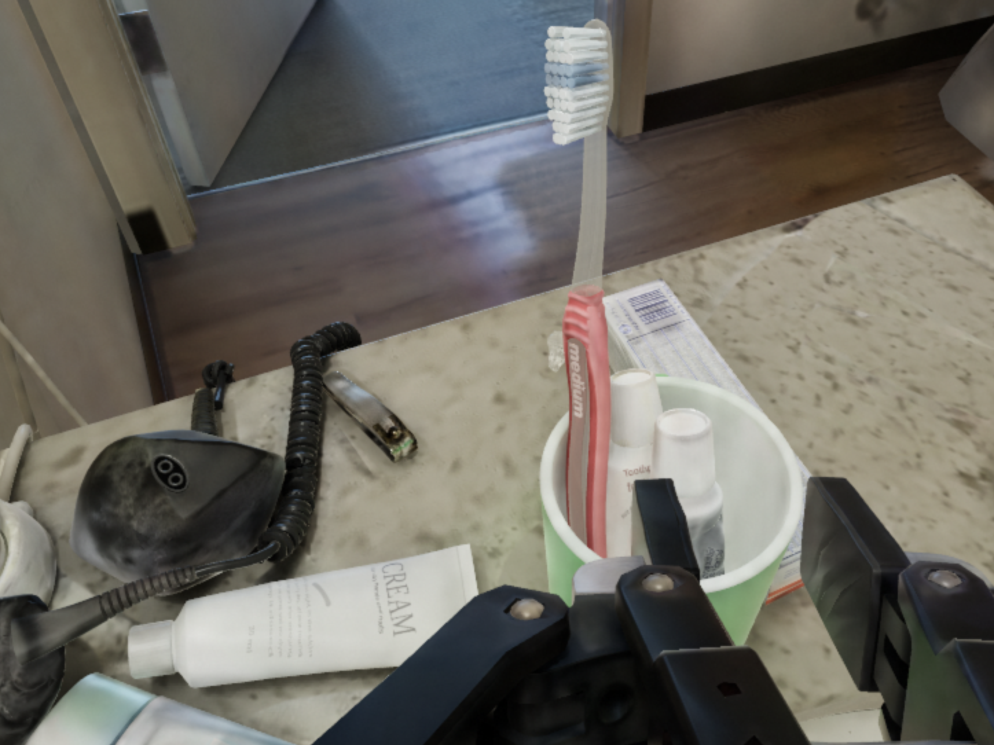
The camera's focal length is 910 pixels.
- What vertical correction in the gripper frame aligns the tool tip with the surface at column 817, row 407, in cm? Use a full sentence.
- For the arm to point straight at the surface at column 817, row 407, its up/down shift in the end effector's frame is 5.0 centimetres down.
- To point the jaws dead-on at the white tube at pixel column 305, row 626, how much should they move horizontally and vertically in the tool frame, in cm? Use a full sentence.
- To center the white tube at pixel column 305, row 626 on the tool axis, the gripper moves 11.6 centimetres to the left and 8.6 centimetres down.
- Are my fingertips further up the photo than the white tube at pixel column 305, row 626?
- Yes.
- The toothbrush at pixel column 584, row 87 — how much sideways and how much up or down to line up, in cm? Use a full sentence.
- To point right at the toothbrush at pixel column 584, row 87, I need to shift 2.6 centimetres to the left and 8.0 centimetres up.
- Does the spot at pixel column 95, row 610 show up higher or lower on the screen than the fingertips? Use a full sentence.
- In the image, the spot at pixel column 95, row 610 appears lower than the fingertips.
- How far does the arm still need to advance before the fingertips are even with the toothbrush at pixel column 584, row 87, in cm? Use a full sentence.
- Measured along the approach axis, the fingertips are short of the toothbrush at pixel column 584, row 87 by 7.8 centimetres.
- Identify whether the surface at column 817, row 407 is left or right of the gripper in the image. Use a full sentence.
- Aligning the TCP with the surface at column 817, row 407 requires a shift to the right.
